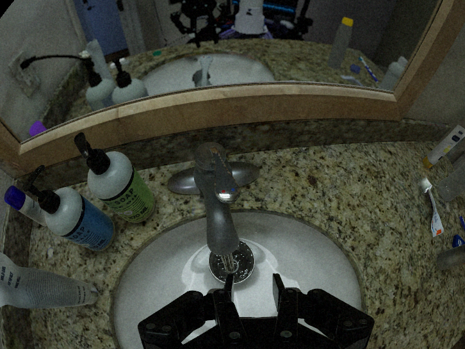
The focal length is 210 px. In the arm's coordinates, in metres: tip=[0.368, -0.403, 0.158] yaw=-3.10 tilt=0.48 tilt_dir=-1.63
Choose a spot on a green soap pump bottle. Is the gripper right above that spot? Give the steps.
Green soap pump bottle: pixel (114, 193)
Spot straight below the gripper: (242, 286)
Gap right in the image ≈ -0.167 m
Gap up in the image ≈ 0.091 m
Image right, in the arm's axes = (cos(yaw), sin(yaw)) = (cos(-3.10), sin(-3.10)) = (-0.999, -0.042)
Image up, in the arm's axes = (-sin(yaw), cos(yaw)) = (0.042, -0.999)
Move = gap right * image right + gap up * image up = -0.167 * (-0.999, -0.042) + 0.091 * (0.042, -0.999) = (0.171, -0.084) m
Target = tip + move = (0.368, -0.403) + (0.171, -0.084) = (0.539, -0.487) m
Length of the move = sqrt(0.171^2 + (-0.084)^2) = 0.191 m
Lined up (within 0.02 m)? 0.191 >= 0.02, so no
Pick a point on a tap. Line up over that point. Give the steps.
Tap: pixel (218, 214)
Spot straight below the gripper: (242, 286)
Gap right in the image ≈ -0.038 m
Gap up in the image ≈ 0.079 m
Image right, in the arm's axes = (cos(yaw), sin(yaw)) = (cos(-3.10), sin(-3.10)) = (-0.999, -0.042)
Image up, in the arm's axes = (-sin(yaw), cos(yaw)) = (0.042, -0.999)
Move = gap right * image right + gap up * image up = -0.038 * (-0.999, -0.042) + 0.079 * (0.042, -0.999) = (0.041, -0.077) m
Target = tip + move = (0.368, -0.403) + (0.041, -0.077) = (0.409, -0.480) m
Length of the move = sqrt(0.041^2 + (-0.077)^2) = 0.087 m
Lined up to begin with (within 0.02 m)? 0.087 >= 0.02, so no
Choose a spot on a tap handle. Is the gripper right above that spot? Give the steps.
Tap handle: pixel (225, 188)
Spot straight below the gripper: (242, 286)
Gap right in the image ≈ -0.028 m
Gap up in the image ≈ 0.093 m
Image right, in the arm's axes = (cos(yaw), sin(yaw)) = (cos(-3.10), sin(-3.10)) = (-0.999, -0.042)
Image up, in the arm's axes = (-sin(yaw), cos(yaw)) = (0.042, -0.999)
Move = gap right * image right + gap up * image up = -0.028 * (-0.999, -0.042) + 0.093 * (0.042, -0.999) = (0.032, -0.092) m
Target = tip + move = (0.368, -0.403) + (0.032, -0.092) = (0.400, -0.495) m
Length of the move = sqrt(0.032^2 + (-0.092)^2) = 0.097 m
Lined up (within 0.02 m)? 0.097 >= 0.02, so no
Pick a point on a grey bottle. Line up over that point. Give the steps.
Grey bottle: pixel (451, 260)
Spot straight below the gripper: (242, 286)
Gap right in the image ≈ 0.413 m
Gap up in the image ≈ -0.014 m (measured parallel to the ground, though from here the point appears above the landing spot)
Image right, in the arm's axes = (cos(yaw), sin(yaw)) = (cos(-3.10), sin(-3.10)) = (-0.999, -0.042)
Image up, in the arm's axes = (-sin(yaw), cos(yaw)) = (0.042, -0.999)
Move = gap right * image right + gap up * image up = 0.413 * (-0.999, -0.042) + (-0.014) * (0.042, -0.999) = (-0.413, -0.003) m
Target = tip + move = (0.368, -0.403) + (-0.413, -0.003) = (-0.045, -0.406) m
Length of the move = sqrt((-0.413)^2 + (-0.003)^2) = 0.413 m
Lined up to begin with (within 0.02 m)? 0.413 >= 0.02, so no
